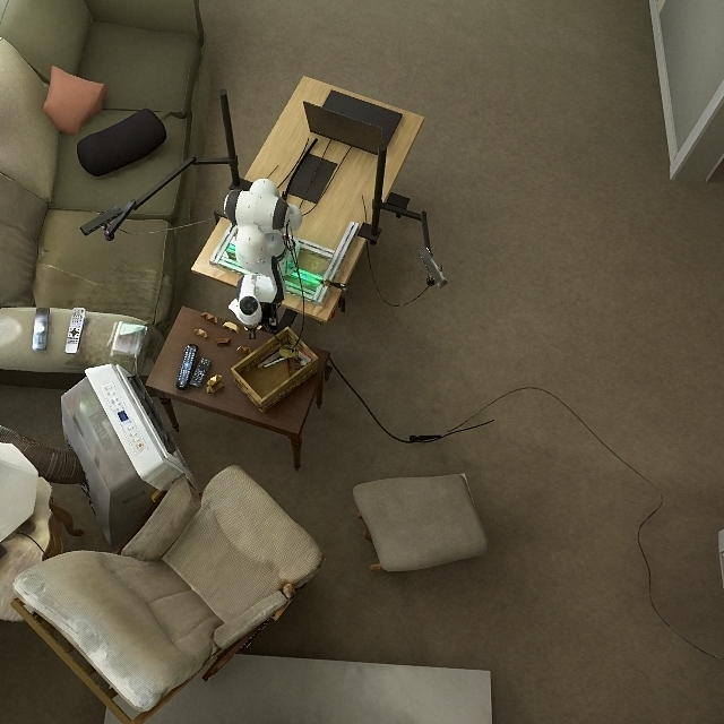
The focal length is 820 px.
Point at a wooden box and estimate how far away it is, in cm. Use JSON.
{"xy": [275, 377], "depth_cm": 337.9}
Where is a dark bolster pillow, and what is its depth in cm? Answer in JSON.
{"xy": [137, 128], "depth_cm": 384.8}
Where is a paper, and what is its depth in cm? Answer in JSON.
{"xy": [131, 336], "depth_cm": 329.5}
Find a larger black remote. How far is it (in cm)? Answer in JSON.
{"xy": [181, 381], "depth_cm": 332.3}
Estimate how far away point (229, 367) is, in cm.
339.7
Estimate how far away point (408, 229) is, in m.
4.42
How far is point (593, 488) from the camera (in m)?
3.86
